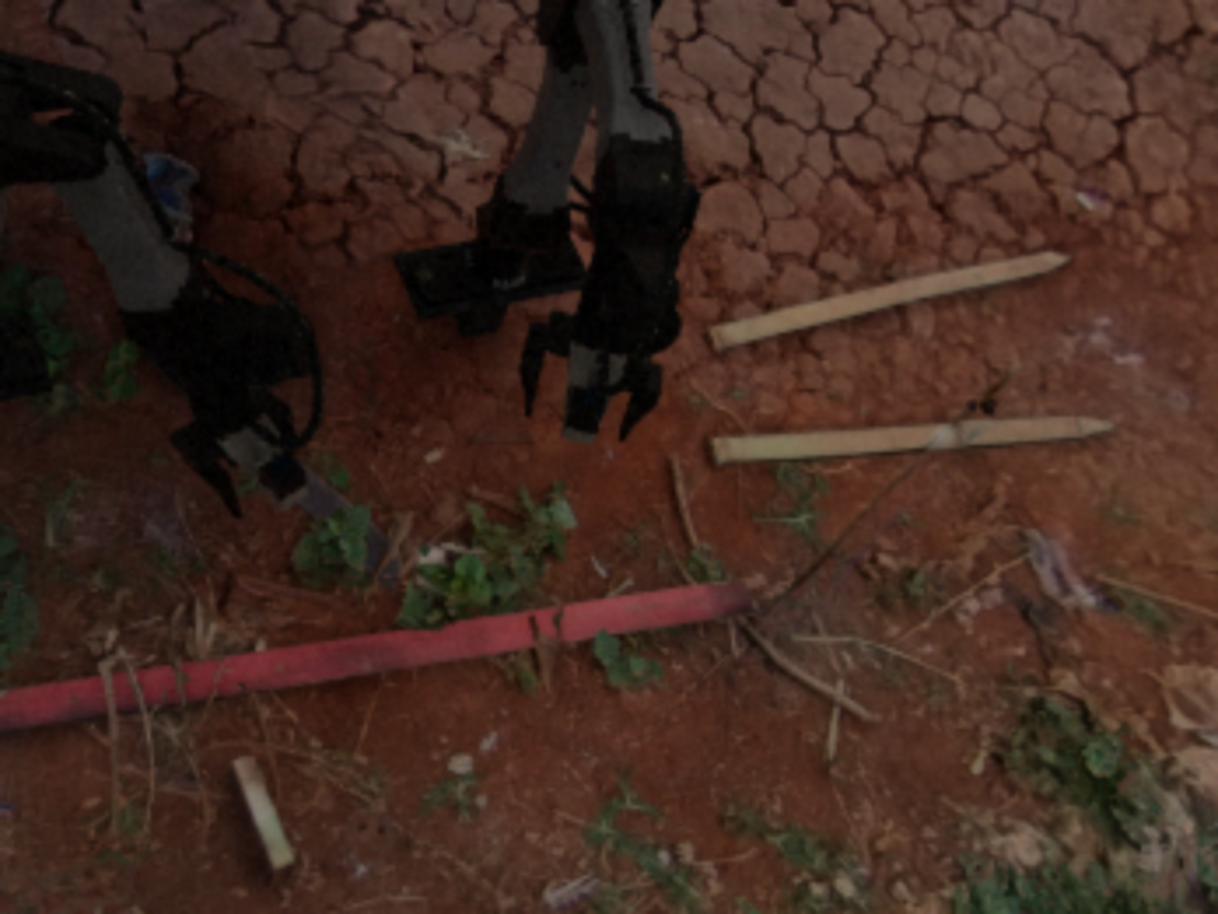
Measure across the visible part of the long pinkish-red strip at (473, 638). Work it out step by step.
Physical span ≈ 65.6 cm
Endpoints: (140, 690), (752, 596)
Apparent span = √((752 − 140)² + (690 − 596)²) = 619 px
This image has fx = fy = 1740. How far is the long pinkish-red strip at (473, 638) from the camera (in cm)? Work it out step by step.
Distance from the camera = focal length × physical span ÷ apparent span = 1740 × 65.6 ÷ 619 = 184.4 cm
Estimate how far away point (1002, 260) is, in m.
2.450
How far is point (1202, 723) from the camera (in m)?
2.156
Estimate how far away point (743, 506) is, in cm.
204.6
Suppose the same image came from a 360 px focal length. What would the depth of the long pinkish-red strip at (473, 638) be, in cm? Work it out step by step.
Distance from the camera = focal length × physical span ÷ apparent span = 360 × 65.6 ÷ 619 = 38.2 cm
